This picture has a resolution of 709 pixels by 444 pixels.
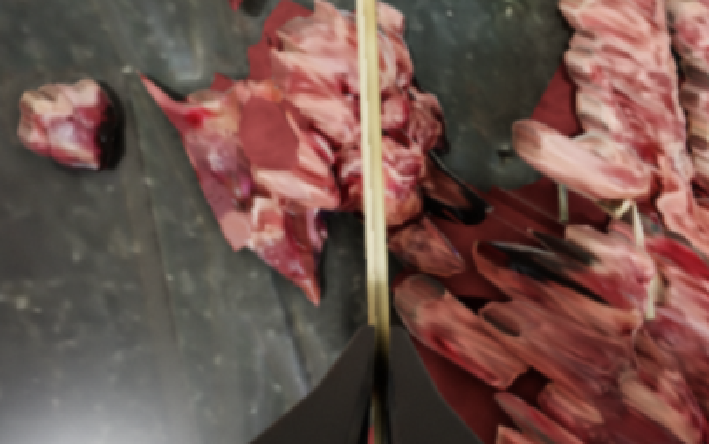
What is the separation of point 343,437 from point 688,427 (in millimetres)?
174

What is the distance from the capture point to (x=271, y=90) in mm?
241

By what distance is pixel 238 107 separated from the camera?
0.238 m

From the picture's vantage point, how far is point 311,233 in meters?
0.238

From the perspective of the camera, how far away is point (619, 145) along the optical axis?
23.2cm

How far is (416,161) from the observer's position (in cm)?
23.3

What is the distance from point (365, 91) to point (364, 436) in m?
0.077

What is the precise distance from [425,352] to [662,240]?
0.122 metres

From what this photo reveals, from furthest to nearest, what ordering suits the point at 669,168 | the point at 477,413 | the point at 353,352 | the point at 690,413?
1. the point at 669,168
2. the point at 477,413
3. the point at 690,413
4. the point at 353,352

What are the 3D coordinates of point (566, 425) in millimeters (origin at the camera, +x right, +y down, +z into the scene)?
(84, 80, 189)

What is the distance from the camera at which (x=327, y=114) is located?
0.233 metres

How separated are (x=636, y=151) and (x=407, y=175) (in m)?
0.114

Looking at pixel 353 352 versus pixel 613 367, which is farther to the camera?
pixel 613 367

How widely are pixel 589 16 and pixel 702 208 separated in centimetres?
12.1

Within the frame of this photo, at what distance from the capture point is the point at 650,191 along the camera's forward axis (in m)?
0.234

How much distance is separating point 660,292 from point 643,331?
0.021 m

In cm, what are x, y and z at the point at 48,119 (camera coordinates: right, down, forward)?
(-13.9, -4.6, 22.9)

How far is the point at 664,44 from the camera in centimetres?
24.9

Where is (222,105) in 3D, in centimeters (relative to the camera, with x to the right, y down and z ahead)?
(-6.2, -5.5, 23.6)

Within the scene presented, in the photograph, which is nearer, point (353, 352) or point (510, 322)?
point (353, 352)

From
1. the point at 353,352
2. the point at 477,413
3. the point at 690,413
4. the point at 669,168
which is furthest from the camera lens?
the point at 669,168

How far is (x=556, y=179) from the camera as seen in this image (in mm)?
246

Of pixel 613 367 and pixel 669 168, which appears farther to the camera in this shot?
pixel 669 168
